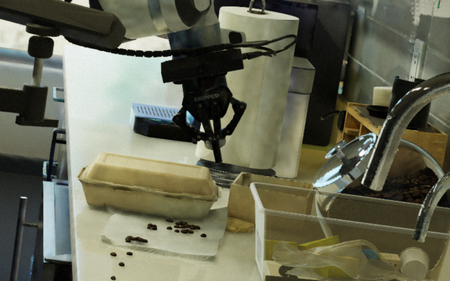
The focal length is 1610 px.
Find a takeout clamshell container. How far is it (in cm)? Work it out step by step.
Position in the image: (132, 184)
Opposite edges: (76, 176), (221, 196)
Apparent size = sqrt((221 - 76)^2 + (196 - 176)^2) = 146 px
True size: about 24.0 cm
Distance from the camera = focal length * true size / apparent size = 1610 * 24.0 / 146 = 264.7 cm
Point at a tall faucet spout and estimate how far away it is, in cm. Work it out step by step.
Position in the image: (377, 170)
Opposite edges: (362, 184), (439, 74)
Apparent size = sqrt((439 - 362)^2 + (184 - 74)^2) = 134 px
True size: about 16.2 cm
Distance from the camera = focal length * true size / apparent size = 1610 * 16.2 / 134 = 194.6 cm
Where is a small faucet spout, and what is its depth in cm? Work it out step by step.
Position in the image: (442, 185)
Opposite edges: (415, 240), (446, 173)
Apparent size = sqrt((446 - 415)^2 + (240 - 173)^2) = 74 px
True size: about 9.8 cm
Distance from the camera = focal length * true size / apparent size = 1610 * 9.8 / 74 = 213.2 cm
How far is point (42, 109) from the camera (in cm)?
176.8
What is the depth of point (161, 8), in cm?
250.1
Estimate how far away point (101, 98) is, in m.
3.79
